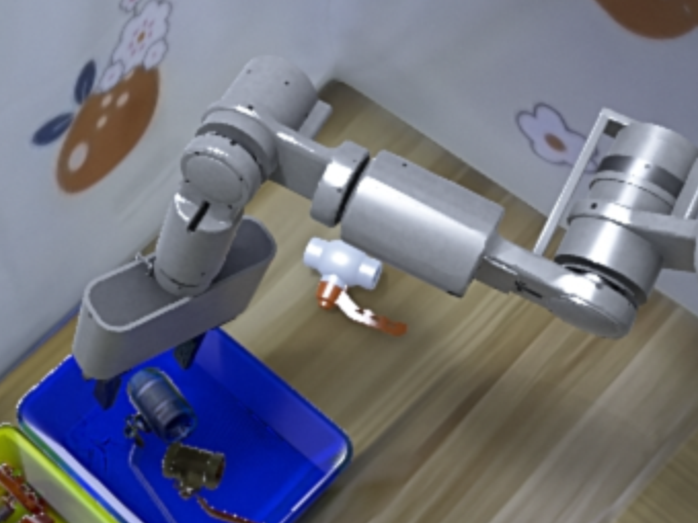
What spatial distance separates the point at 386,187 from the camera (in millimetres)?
957

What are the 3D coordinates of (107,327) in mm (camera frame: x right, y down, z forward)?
(-178, 48, 1050)

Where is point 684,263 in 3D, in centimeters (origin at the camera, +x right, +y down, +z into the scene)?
(22.6, 0.1, 95.6)

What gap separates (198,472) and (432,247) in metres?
0.41

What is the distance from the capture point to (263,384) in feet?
4.14

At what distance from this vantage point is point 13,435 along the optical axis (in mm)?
1241

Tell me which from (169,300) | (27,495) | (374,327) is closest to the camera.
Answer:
(169,300)

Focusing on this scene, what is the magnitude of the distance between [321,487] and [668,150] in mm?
418

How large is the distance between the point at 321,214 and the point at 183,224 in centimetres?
10.1

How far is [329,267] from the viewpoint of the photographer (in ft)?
4.44

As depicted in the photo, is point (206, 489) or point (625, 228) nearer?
point (625, 228)

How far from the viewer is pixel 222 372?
1309mm

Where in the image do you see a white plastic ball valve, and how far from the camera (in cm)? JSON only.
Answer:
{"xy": [352, 267], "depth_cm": 134.9}

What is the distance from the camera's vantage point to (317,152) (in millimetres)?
974

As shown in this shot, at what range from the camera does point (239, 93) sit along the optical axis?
0.99 metres

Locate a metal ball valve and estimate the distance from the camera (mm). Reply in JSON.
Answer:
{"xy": [157, 417], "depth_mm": 1277}

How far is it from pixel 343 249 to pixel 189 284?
1.033ft

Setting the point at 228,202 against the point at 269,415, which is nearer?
the point at 228,202

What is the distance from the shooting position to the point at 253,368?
4.134 ft
